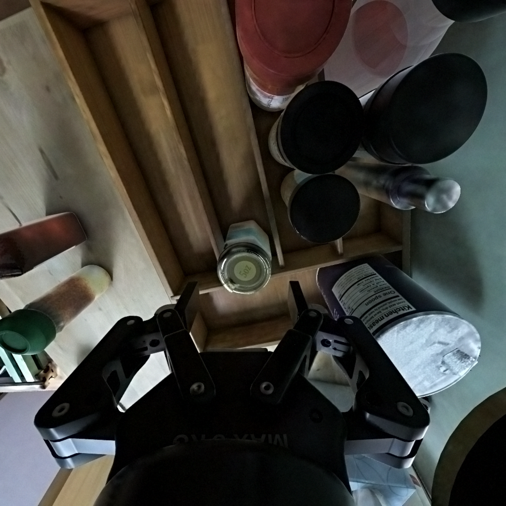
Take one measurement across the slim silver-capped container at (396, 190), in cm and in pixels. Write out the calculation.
True span ≈ 2.6 cm
Opposite edges: (395, 207), (399, 165)
Span in the image = √((399 − 395)² + (207 − 165)²) = 42 px
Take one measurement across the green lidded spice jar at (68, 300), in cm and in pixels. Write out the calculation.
True span ≈ 8.8 cm
Opposite edges: (45, 316), (108, 274)
Span in the image = √((108 − 45)² + (316 − 274)²) = 76 px
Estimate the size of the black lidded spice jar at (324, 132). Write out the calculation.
True span ≈ 4.6 cm
Opposite edges: (286, 106), (354, 153)
Span in the image = √((354 − 286)² + (153 − 106)²) = 83 px
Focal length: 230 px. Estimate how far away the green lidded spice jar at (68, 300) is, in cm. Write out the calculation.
Distance = focal length × true span / span in the image = 230 × 8.8 / 76 = 26.6 cm
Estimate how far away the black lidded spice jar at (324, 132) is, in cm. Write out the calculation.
Distance = focal length × true span / span in the image = 230 × 4.6 / 83 = 12.7 cm
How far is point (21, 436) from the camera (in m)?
1.298
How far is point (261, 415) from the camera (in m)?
0.084
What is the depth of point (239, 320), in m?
0.328
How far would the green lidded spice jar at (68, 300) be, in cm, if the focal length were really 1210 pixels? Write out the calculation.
Distance = focal length × true span / span in the image = 1210 × 8.8 / 76 = 140.1 cm
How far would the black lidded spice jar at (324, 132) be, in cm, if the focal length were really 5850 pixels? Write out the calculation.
Distance = focal length × true span / span in the image = 5850 × 4.6 / 83 = 324.2 cm
